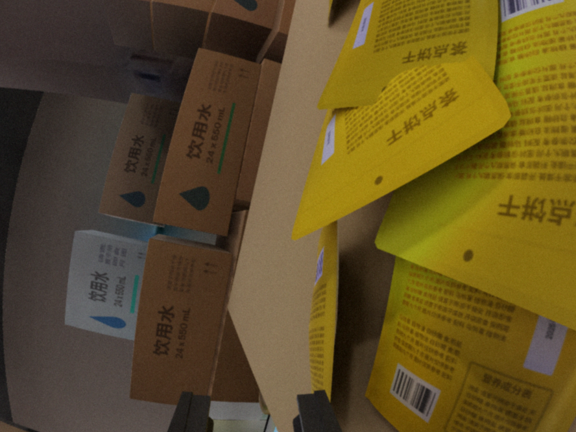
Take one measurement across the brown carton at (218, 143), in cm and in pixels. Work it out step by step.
Physical size ≈ 21.3 cm
Edges: (172, 134), (244, 148)
Apparent size = √((244 - 172)² + (148 - 134)²) = 73 px
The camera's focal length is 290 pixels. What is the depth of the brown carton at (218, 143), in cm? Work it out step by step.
Depth = focal length · physical size / apparent size = 290 · 21.3 / 73 = 84.6 cm
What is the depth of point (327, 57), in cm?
40.0
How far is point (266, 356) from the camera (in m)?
0.40
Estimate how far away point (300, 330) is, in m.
0.33
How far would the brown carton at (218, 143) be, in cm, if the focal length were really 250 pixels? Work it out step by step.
Depth = focal length · physical size / apparent size = 250 · 21.3 / 73 = 72.9 cm
